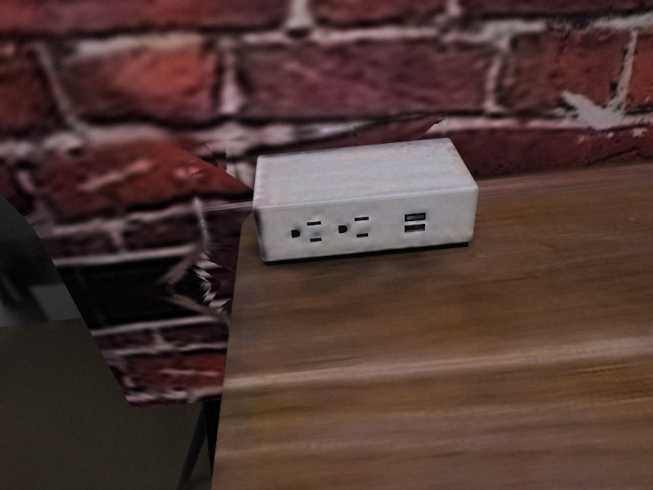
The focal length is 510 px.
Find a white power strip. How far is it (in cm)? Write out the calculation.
Position in the image: (340, 193)
Endpoints: (252, 211), (478, 190)
Apparent size = sqrt((478 - 252)^2 + (211 - 190)^2) = 227 px
Real size: about 13.8 cm
Depth = focal length * real size / apparent size = 510 * 13.8 / 227 = 31.0 cm
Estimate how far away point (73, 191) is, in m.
0.382
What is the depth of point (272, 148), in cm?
37.5
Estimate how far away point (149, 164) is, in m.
0.375
